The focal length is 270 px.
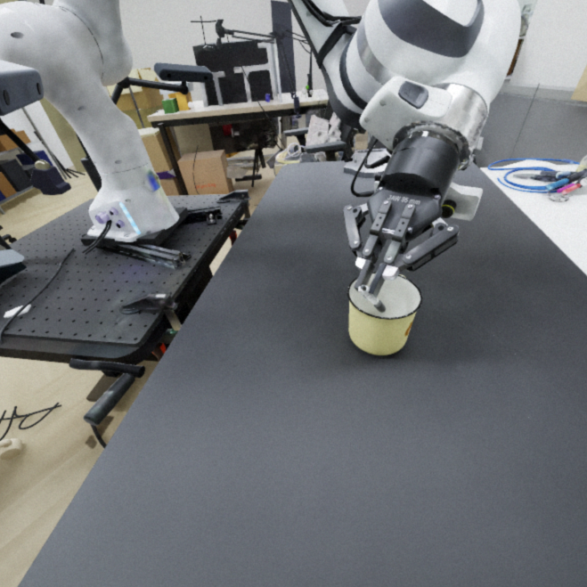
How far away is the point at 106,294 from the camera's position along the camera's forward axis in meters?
0.558

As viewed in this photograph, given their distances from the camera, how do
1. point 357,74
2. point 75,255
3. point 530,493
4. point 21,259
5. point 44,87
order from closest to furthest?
1. point 530,493
2. point 357,74
3. point 44,87
4. point 21,259
5. point 75,255

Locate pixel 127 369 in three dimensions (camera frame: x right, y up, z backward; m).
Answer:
(-0.260, -0.120, -0.426)

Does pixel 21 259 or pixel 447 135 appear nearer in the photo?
pixel 447 135

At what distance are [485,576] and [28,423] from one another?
163.2 centimetres

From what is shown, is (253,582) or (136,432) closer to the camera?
(253,582)

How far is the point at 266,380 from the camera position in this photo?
0.383 metres

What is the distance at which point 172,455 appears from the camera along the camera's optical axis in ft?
1.043

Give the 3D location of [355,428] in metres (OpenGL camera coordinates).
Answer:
(0.074, -0.161, -0.325)

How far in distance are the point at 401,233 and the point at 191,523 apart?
365 millimetres

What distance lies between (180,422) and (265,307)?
8.87 inches

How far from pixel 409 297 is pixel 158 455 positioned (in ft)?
1.242

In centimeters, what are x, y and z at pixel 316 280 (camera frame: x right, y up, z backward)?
(4.6, 2.5, -54.6)

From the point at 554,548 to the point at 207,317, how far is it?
490mm

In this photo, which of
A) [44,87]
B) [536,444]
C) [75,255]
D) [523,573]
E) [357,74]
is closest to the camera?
[523,573]

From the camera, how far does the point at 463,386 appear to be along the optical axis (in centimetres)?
35.3

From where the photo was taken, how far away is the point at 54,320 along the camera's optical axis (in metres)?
0.509

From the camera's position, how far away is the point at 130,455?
322mm

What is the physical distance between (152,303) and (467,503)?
0.513 m

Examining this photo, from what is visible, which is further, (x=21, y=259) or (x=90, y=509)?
(x=21, y=259)

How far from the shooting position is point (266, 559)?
0.801 ft

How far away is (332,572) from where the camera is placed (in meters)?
0.235

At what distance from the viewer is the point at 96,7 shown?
0.452 m
